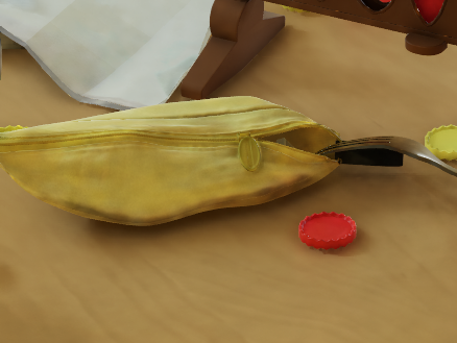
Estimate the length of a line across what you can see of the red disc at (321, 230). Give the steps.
Physical span ~ 3.2 cm
Opposite edges: (298, 230), (355, 230)
Apparent span = 355 - 298 = 57 px
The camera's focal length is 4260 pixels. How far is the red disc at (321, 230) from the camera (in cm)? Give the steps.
Depth = focal length * physical span / apparent span = 4260 * 3.2 / 57 = 239.2 cm
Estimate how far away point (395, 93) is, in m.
2.495
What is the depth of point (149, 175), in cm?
234.9
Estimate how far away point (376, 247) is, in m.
2.340
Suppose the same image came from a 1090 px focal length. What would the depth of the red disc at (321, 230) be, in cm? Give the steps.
Depth = focal length * physical span / apparent span = 1090 * 3.2 / 57 = 61.2 cm
